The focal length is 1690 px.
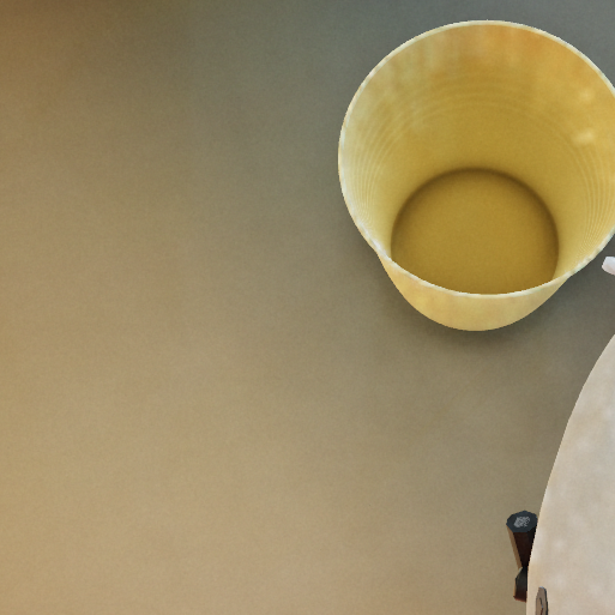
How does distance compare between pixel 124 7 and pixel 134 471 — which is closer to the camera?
pixel 134 471

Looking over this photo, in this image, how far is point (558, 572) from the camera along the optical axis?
8.02 inches

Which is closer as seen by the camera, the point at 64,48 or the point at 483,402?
the point at 483,402

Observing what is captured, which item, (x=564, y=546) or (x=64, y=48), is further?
(x=64, y=48)

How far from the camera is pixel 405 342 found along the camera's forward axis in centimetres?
51.9

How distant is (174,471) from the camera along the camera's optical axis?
0.513 meters

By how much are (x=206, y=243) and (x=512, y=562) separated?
0.136m

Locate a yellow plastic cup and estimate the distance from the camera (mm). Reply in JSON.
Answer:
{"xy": [482, 215], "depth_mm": 525}

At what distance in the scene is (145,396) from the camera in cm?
52.0

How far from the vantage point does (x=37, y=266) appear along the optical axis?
53.2cm

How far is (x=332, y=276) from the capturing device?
1.726ft

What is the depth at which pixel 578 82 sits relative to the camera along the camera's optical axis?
0.458 m

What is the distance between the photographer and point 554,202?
1.695 feet

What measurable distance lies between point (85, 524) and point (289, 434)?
0.221 feet

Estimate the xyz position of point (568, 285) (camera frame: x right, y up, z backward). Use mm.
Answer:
(80, 7, -521)

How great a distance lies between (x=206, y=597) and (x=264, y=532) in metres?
0.026

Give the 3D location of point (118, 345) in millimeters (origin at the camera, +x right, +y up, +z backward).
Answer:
(-59, -12, -524)
